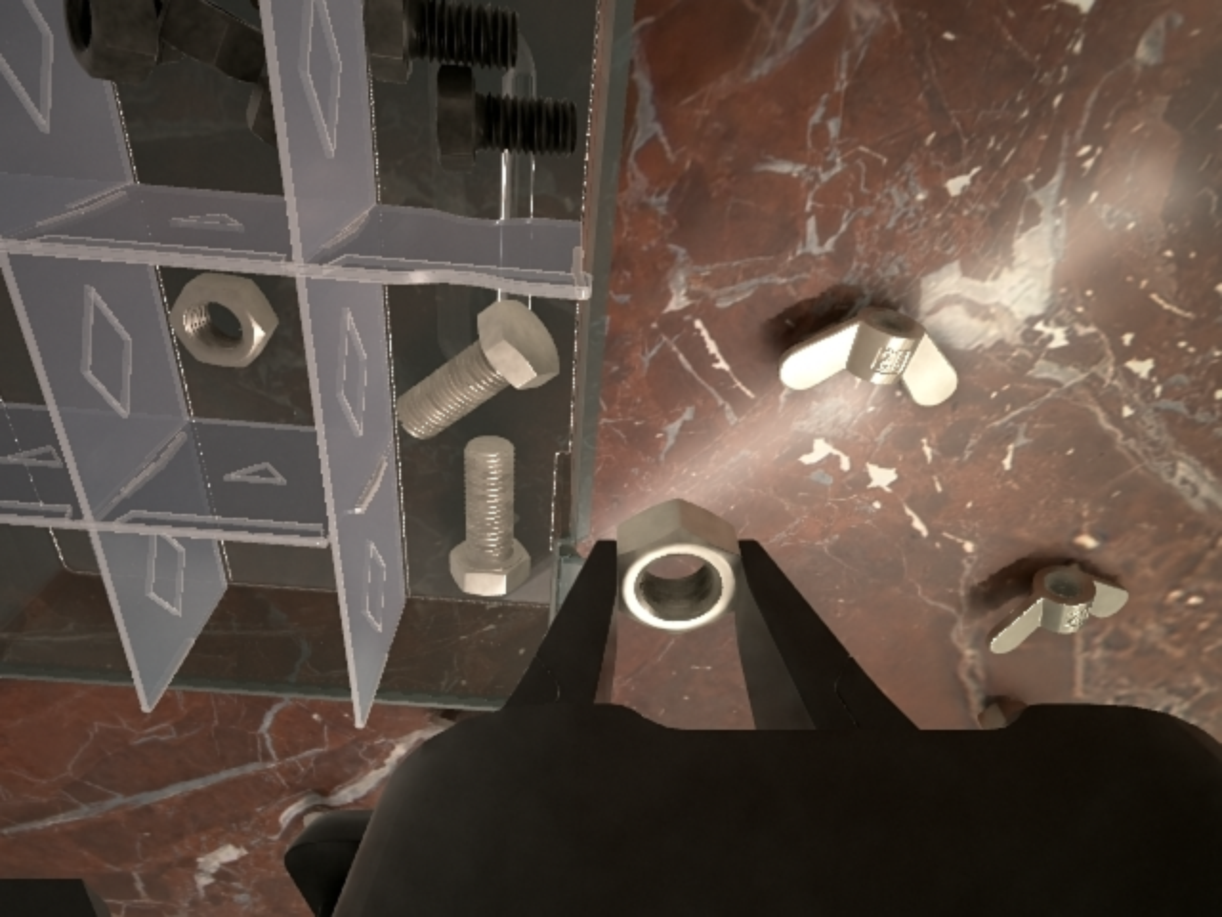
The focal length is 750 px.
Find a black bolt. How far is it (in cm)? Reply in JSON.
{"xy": [459, 29], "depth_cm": 16.9}
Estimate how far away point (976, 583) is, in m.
0.274
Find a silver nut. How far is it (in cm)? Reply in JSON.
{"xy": [667, 518], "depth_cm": 14.1}
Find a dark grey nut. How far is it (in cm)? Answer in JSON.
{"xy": [216, 35], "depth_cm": 16.2}
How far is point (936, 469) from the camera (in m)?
0.248
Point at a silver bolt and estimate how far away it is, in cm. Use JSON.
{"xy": [514, 358], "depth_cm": 19.9}
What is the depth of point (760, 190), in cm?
20.3
